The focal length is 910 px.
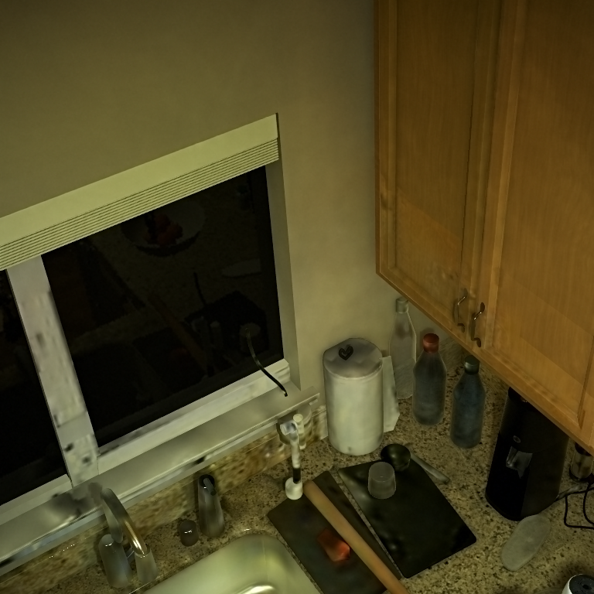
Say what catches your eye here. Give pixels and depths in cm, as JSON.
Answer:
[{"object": "black mat", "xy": [425, 529], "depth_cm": 223.8}, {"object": "blue bottle", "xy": [472, 413], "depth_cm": 232.8}, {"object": "paper towel roll", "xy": [373, 394], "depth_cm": 229.9}, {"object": "orange-red block", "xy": [335, 554], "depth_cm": 218.5}]

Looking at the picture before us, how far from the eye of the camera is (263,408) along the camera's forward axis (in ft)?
7.593

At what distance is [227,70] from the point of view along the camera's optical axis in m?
1.706

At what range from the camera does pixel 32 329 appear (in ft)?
6.045

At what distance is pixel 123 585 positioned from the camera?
2169 mm

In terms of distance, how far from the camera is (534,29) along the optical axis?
145.0cm

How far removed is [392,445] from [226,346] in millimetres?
535

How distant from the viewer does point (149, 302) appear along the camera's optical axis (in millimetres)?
2007

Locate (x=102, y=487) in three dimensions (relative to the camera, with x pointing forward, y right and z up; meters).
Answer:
(2.145, -0.458, -0.449)

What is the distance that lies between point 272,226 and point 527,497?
0.890 metres

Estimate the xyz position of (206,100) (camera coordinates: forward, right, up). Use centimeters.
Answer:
(171.7, -17.0, 36.9)

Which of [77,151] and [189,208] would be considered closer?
[77,151]

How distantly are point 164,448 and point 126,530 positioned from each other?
1.260 feet

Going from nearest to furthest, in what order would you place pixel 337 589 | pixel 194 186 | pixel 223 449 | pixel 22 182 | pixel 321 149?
pixel 22 182
pixel 194 186
pixel 321 149
pixel 337 589
pixel 223 449

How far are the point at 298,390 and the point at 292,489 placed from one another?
9.88 inches

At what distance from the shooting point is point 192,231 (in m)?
1.967

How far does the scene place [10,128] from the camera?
152.9 cm

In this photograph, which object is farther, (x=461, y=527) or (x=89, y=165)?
(x=461, y=527)
